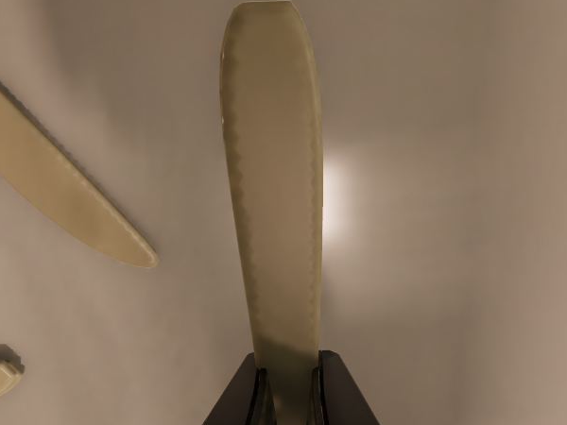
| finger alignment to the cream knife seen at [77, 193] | Left 5.4 cm, up 1.7 cm |
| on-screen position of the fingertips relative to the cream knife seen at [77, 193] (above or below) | Below |
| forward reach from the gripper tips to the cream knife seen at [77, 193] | 4.8 cm |
